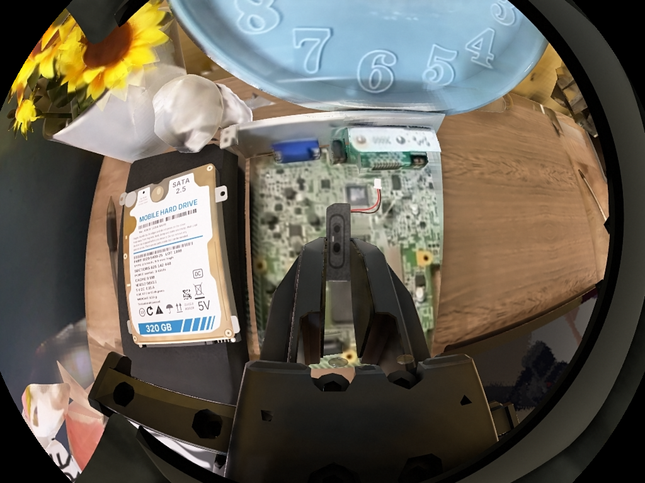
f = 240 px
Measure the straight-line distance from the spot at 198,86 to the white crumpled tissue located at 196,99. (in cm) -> 1.0
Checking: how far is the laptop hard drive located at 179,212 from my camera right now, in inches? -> 4.6
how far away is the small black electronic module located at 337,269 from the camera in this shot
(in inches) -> 4.1
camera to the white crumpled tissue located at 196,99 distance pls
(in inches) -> 4.1
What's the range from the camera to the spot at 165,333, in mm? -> 104
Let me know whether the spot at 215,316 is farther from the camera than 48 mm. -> yes
